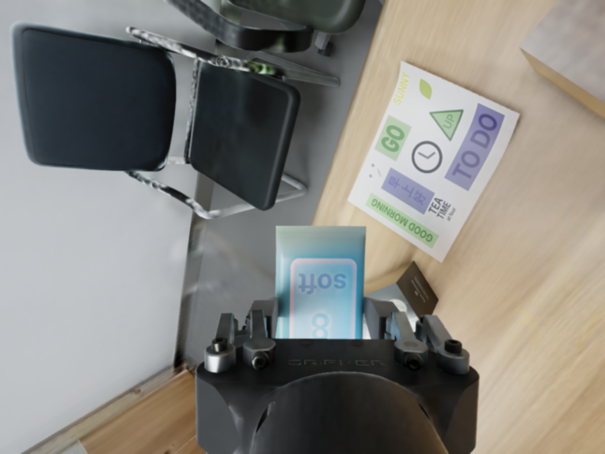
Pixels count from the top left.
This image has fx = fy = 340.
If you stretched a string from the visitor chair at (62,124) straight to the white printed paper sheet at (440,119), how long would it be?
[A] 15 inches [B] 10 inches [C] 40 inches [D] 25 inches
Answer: C
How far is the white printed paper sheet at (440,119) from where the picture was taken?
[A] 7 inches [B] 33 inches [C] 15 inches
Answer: C
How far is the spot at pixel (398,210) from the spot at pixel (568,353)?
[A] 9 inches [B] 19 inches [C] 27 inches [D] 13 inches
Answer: A
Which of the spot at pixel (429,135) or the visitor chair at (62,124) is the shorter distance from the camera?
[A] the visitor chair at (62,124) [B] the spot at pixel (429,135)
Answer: B
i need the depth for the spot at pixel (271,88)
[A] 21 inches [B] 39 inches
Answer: B
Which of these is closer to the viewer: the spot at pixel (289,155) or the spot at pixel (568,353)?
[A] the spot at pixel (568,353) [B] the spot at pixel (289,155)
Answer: A
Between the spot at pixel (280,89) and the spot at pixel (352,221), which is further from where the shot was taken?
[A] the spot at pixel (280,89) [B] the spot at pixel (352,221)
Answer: A
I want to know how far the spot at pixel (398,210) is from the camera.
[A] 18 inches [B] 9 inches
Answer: A
